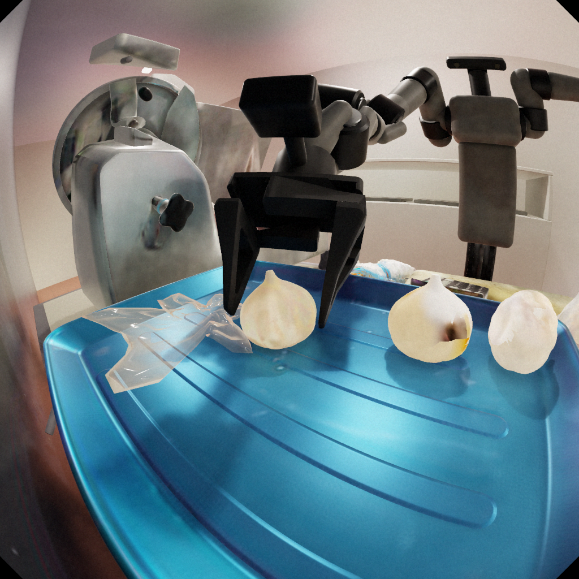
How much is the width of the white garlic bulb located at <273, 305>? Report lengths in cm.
4.2
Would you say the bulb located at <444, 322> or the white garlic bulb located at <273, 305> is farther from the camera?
white garlic bulb
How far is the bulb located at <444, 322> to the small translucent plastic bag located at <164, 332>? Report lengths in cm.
16.8
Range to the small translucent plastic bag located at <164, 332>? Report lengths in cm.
16.8
